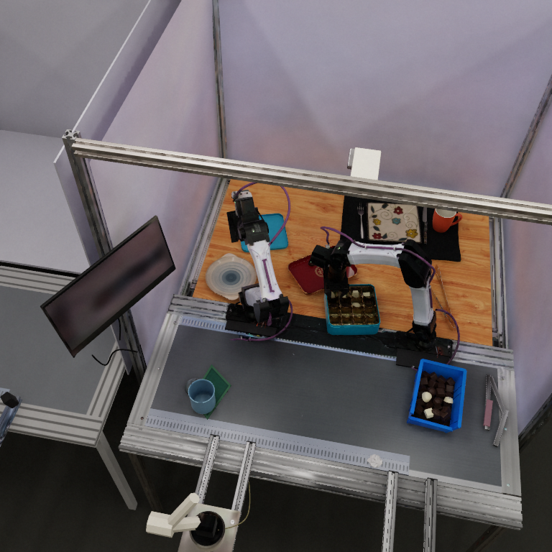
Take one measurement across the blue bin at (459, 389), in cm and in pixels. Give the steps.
Real span: about 21.0 cm
Edges: (432, 429), (445, 364)
Span in the image = sqrt((445 - 432)^2 + (429 - 364)^2) = 66 px
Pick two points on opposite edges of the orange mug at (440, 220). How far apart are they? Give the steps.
Real span: about 10.2 cm
Edges: (432, 219), (457, 223)
Span in the image = sqrt((457 - 432)^2 + (223 - 219)^2) = 25 px
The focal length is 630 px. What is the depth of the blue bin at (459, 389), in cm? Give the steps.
Distance from the camera = focal length * real span / span in the image = 630 * 21.0 / 66 = 200.5 cm
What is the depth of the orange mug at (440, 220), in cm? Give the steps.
Distance from the camera = focal length * real span / span in the image = 630 * 10.2 / 25 = 257.0 cm
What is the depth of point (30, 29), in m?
2.427
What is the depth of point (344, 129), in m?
2.525
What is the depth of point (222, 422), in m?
2.021
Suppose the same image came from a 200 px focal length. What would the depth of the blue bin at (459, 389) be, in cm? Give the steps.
Distance from the camera = focal length * real span / span in the image = 200 * 21.0 / 66 = 63.6 cm
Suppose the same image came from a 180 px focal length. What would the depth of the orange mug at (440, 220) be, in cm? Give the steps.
Distance from the camera = focal length * real span / span in the image = 180 * 10.2 / 25 = 73.4 cm
